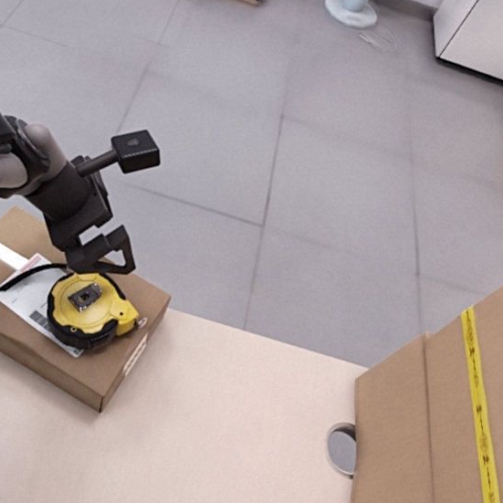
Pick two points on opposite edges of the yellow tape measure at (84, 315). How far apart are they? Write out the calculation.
Physical size ≈ 8.9 cm
Edge pixels: (57, 340), (118, 287)
Apparent size = √((118 - 57)² + (340 - 287)²) = 81 px
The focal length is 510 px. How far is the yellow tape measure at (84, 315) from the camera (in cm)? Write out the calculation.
Distance = focal length × physical size / apparent size = 510 × 8.9 / 81 = 56.0 cm
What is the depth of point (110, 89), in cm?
198.3
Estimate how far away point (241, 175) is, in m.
1.90
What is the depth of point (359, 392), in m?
0.70
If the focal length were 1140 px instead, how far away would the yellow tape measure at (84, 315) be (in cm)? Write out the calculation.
Distance = focal length × physical size / apparent size = 1140 × 8.9 / 81 = 125.3 cm
